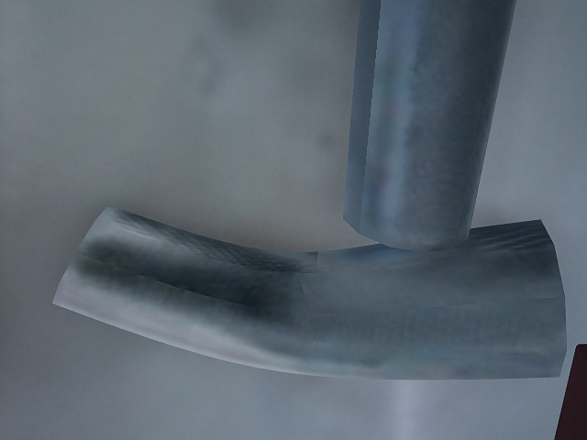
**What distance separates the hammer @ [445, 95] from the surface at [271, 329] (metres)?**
About 0.070 metres.

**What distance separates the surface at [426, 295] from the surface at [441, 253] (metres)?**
About 0.012 metres.

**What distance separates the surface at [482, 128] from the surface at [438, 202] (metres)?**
About 0.019 metres.

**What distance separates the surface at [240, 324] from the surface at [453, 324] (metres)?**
About 0.051 metres.

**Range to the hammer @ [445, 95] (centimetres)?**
About 14.6 centimetres.

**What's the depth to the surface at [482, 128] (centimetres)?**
About 15.5 centimetres.

